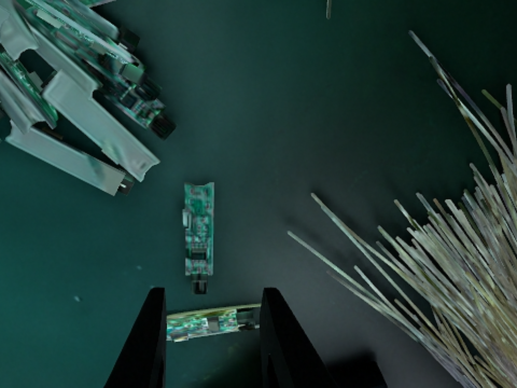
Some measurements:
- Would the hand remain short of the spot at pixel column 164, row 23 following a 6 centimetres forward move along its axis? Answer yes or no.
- no
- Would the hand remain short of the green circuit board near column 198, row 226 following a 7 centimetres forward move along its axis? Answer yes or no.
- no
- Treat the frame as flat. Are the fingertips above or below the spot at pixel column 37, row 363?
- above
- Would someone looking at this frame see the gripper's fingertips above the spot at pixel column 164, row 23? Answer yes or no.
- no
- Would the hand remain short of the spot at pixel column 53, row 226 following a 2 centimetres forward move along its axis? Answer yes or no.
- yes
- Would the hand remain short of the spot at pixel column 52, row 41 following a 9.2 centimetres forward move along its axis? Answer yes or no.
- no
